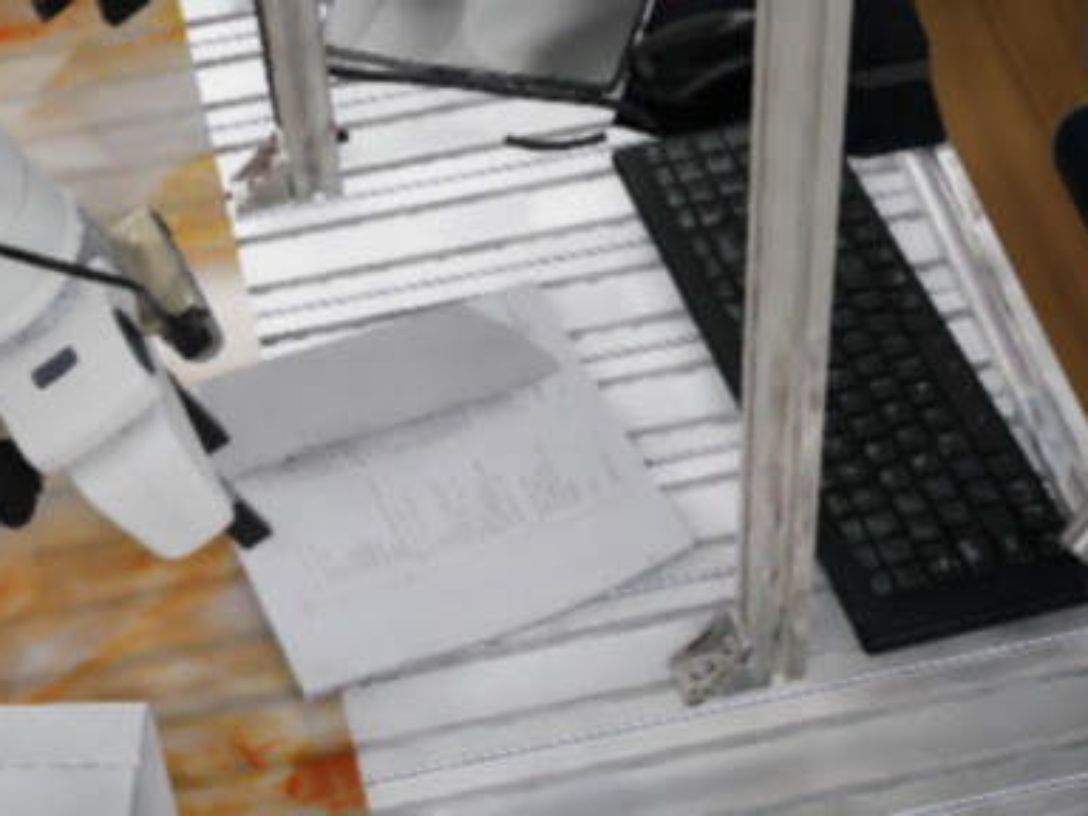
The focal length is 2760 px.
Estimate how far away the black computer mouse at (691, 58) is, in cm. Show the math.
Actual span ≈ 5.2 cm
Endpoints: (691, 17), (691, 104)
Span in pixels = 104 - 17 = 87 px
Distance from the camera = focal length × actual span / span in pixels = 2760 × 5.2 / 87 = 165.0 cm
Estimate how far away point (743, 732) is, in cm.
131.3
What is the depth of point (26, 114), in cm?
165.2
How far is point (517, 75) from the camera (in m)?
1.632
